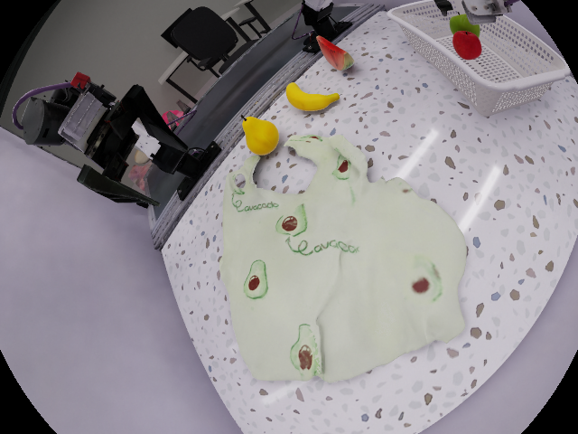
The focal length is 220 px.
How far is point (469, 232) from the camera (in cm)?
22.9
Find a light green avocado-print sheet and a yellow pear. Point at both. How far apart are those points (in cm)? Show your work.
Light green avocado-print sheet: at (318, 258), depth ~ 31.6 cm
Yellow pear: at (254, 127), depth ~ 41.0 cm
Offset across the image ~ 26.4 cm
Depth offset = 41.0 - 31.6 = 9.4 cm
Distance = sqrt(offset across the image**2 + depth offset**2) = sqrt(26.4**2 + 9.4**2) = 28.0 cm
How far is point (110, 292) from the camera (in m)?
0.38
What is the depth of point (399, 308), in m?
0.25
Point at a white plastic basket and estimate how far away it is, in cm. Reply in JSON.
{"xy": [480, 104], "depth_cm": 22.1}
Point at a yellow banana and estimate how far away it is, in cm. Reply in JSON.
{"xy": [312, 99], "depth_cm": 40.8}
